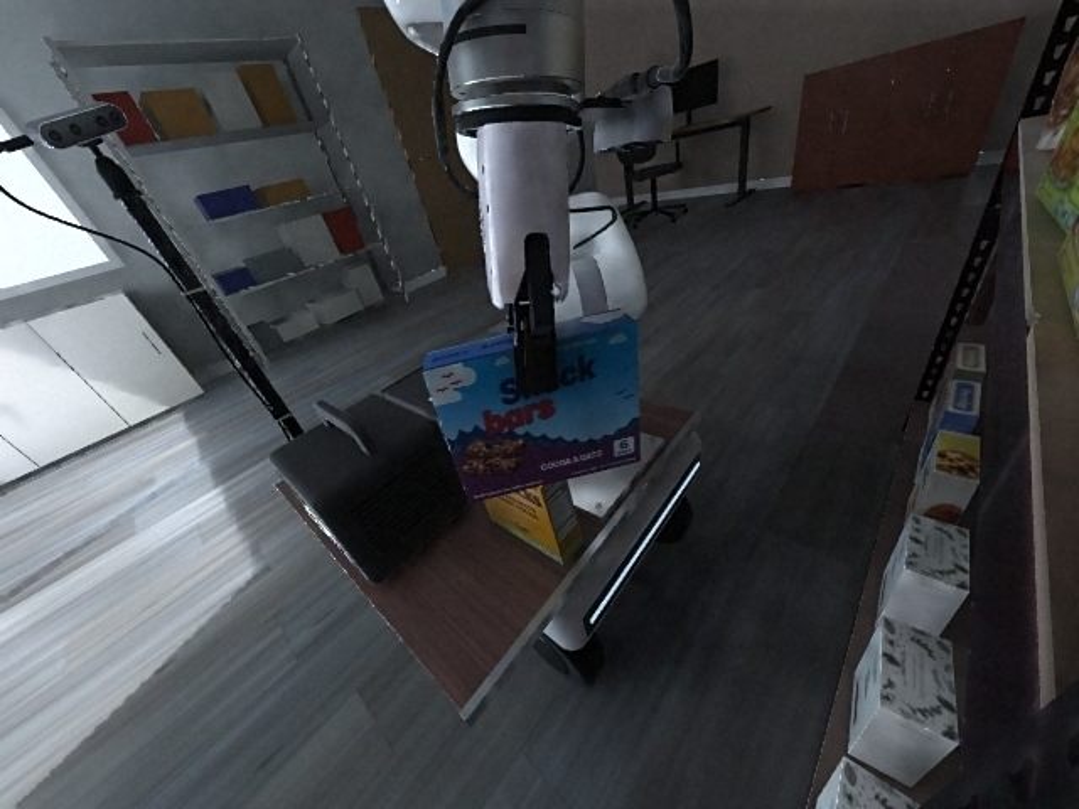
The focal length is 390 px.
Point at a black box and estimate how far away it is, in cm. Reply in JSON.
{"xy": [378, 492], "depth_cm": 52.6}
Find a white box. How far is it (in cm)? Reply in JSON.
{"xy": [916, 701], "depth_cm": 45.2}
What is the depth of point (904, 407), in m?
1.181
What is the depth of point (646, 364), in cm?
171.0
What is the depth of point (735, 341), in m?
1.711
